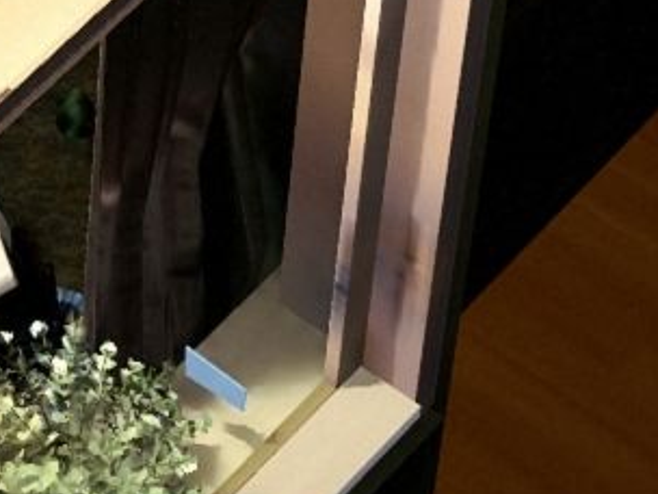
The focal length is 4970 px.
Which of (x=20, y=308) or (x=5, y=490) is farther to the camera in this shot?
(x=20, y=308)

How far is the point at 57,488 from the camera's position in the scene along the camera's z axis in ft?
11.603

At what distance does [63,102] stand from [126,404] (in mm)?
632

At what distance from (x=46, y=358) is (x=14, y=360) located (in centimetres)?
2.5

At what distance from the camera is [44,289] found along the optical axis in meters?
4.069

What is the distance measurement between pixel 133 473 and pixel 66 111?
63.9 centimetres

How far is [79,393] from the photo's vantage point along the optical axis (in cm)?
352.5

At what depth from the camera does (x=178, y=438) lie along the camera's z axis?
3562 millimetres

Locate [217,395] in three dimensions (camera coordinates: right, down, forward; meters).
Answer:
(-0.083, 0.110, 3.690)

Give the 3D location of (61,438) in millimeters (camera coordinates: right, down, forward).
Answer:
(-194, 139, 3600)

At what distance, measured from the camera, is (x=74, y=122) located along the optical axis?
4.122 metres

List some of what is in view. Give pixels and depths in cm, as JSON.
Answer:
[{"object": "potted plant", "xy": [76, 473], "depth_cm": 352.6}]

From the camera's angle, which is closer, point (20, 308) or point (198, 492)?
point (198, 492)

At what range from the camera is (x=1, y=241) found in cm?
392.3

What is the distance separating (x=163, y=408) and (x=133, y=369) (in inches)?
1.85

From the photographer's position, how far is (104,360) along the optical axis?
3538 mm

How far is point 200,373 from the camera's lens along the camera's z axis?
368.6 centimetres
